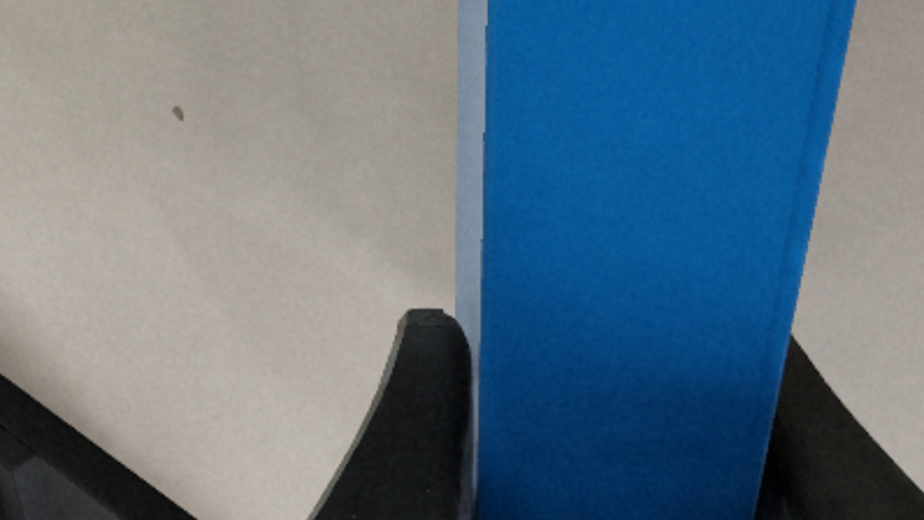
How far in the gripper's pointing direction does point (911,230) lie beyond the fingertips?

It's 0.076 m.

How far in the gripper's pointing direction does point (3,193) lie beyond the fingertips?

It's 0.253 m.

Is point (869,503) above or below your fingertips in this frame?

Point (869,503) appears below the fingertips in the frame.

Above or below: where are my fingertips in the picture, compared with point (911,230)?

In the picture, the fingertips are below point (911,230).

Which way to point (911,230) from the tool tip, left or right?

Looks like right.

